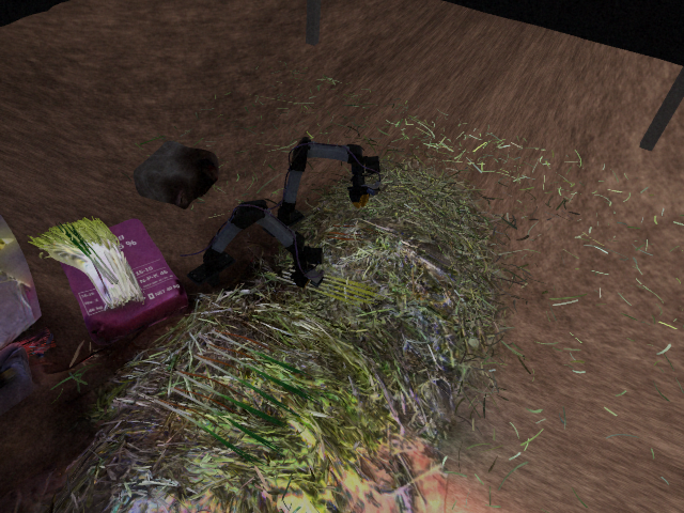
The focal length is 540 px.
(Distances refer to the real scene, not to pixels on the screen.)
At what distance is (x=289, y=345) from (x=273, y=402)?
300mm

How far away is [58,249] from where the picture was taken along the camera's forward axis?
2.255 metres

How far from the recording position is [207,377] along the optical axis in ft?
6.352

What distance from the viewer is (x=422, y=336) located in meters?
2.255

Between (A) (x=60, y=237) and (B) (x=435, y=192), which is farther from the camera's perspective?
(B) (x=435, y=192)

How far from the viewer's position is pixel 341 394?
2.021 m

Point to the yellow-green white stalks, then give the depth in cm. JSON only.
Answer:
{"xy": [106, 243], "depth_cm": 229.6}

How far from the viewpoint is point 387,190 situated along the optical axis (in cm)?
290.3

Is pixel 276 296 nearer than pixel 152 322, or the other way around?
pixel 152 322

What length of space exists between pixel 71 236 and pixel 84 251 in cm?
11.8

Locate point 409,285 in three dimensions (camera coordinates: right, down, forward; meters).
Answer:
(0.294, 0.127, 2.341)

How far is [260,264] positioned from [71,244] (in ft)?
2.670

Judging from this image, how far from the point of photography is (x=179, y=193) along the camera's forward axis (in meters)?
2.751

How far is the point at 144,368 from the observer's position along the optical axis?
2110mm

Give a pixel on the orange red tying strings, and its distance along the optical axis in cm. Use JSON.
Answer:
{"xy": [43, 347], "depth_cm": 215.9}

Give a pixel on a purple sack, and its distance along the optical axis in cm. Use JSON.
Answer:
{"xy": [135, 243], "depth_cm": 238.9}

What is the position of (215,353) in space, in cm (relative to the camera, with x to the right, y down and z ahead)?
(-48.2, 36.8, 206.2)

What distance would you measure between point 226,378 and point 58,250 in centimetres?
92.0

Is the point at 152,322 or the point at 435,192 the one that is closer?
the point at 152,322

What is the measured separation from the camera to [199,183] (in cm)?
283.7
